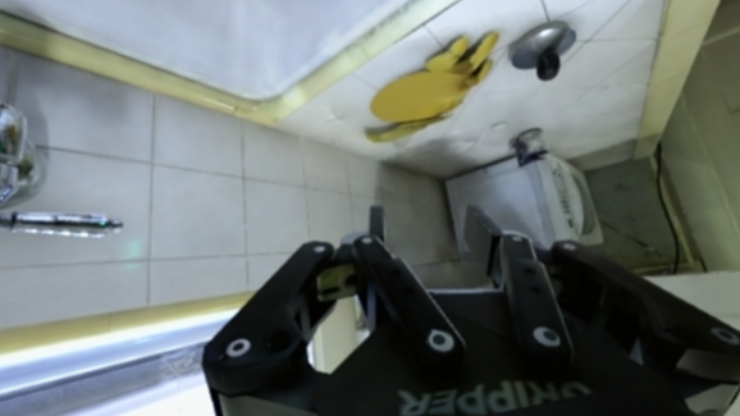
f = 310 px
Where is the faucet lever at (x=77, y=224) relative to my fingertips, in my own frame in millimeters? Leave out the unit. Count right and down and forward as positive.
Answer: (-246, 26, 57)
What's the spacing between the jaw tips and the kettle lid in millimeters? Leave out the unit.
Answer: 317
In which direction and by how much should the end effector translate sideways to align with point (x=182, y=94) in millimeters? Leave out the unit. Count right as positive.
Answer: -268
What's the approach-axis offset to point (x=182, y=94) from the fingertips in millimeters? Leave out the unit.
Answer: 266
